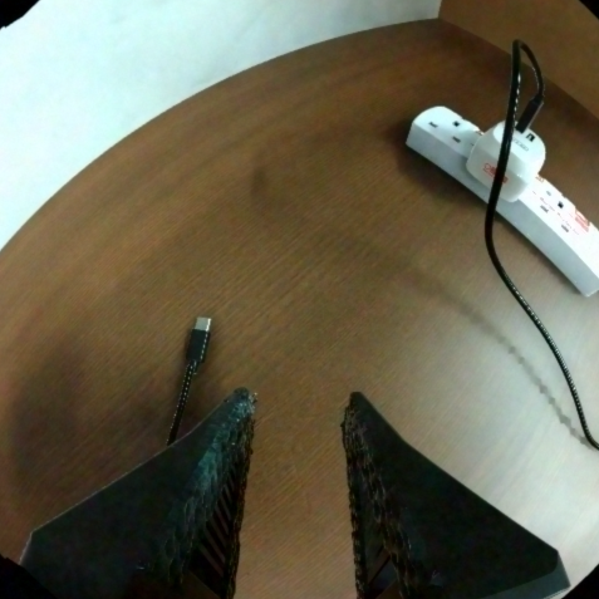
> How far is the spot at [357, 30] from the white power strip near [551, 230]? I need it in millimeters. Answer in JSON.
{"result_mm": 389}
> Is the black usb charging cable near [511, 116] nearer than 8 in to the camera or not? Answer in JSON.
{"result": true}
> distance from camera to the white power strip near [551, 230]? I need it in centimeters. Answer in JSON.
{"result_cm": 17.6}
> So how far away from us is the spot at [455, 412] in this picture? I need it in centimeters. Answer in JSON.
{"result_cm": 15.6}
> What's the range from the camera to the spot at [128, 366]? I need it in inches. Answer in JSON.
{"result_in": 6.7}
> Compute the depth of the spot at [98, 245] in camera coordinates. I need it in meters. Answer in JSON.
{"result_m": 0.203}
